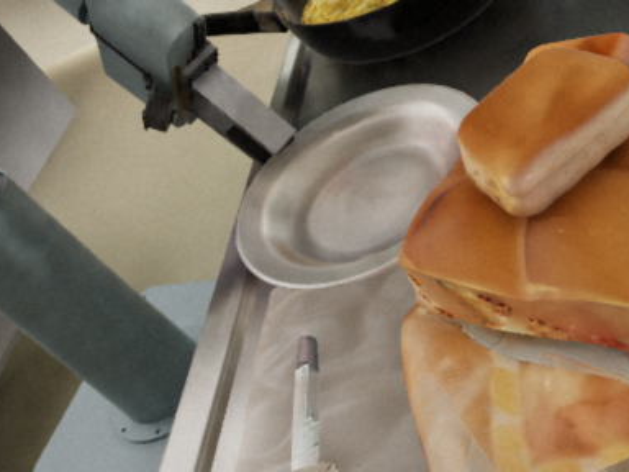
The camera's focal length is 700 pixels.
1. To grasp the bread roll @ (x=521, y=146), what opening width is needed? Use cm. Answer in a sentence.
My estimate is 6.5 centimetres.
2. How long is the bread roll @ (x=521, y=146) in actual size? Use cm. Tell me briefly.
Roughly 9.1 centimetres.
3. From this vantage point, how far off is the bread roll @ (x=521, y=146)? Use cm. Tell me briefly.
Approximately 32.9 centimetres.
